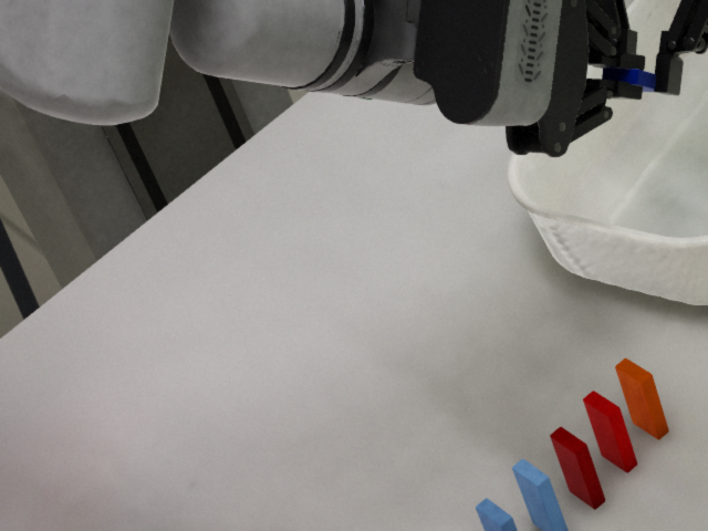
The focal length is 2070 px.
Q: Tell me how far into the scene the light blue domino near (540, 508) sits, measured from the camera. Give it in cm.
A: Somewhere near 99.3cm.
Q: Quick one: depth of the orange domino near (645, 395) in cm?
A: It's roughly 101.1cm from the lens.
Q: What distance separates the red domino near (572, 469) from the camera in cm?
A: 100.1cm.
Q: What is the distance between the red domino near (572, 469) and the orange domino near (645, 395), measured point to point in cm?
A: I get 5.2cm.
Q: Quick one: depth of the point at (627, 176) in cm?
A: Roughly 118.0cm from the viewpoint.
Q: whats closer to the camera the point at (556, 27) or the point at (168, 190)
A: The point at (556, 27) is the nearer one.
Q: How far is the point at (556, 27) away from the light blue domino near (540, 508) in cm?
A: Just about 25.5cm.
